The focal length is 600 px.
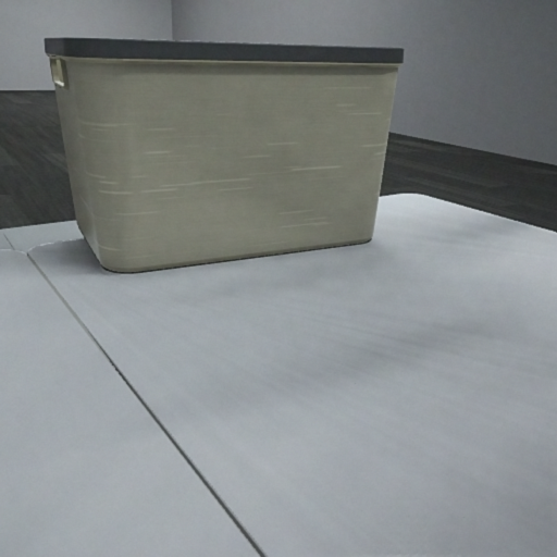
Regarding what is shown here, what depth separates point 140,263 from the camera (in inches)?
23.26

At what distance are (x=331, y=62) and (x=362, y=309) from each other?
0.815 ft

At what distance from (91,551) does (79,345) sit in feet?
0.674

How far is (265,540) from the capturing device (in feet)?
0.911

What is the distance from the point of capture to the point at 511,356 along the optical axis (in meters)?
0.453

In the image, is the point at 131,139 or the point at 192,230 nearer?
the point at 131,139

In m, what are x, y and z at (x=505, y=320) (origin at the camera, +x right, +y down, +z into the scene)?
(0.194, 0.036, 0.514)

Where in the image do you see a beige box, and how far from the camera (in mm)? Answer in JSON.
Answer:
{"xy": [221, 125], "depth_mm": 571}

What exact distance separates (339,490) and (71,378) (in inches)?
7.89

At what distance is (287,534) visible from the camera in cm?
28.1

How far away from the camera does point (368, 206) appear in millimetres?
685

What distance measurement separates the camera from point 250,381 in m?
0.409

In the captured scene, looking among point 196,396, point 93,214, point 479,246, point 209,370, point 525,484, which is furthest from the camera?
point 479,246

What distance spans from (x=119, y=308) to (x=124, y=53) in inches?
8.46

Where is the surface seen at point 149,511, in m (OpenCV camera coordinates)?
(-0.063, 0.113, 0.292)

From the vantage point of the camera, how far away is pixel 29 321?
48.5 cm

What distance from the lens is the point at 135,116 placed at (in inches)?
20.99

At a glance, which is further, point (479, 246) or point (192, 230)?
point (479, 246)
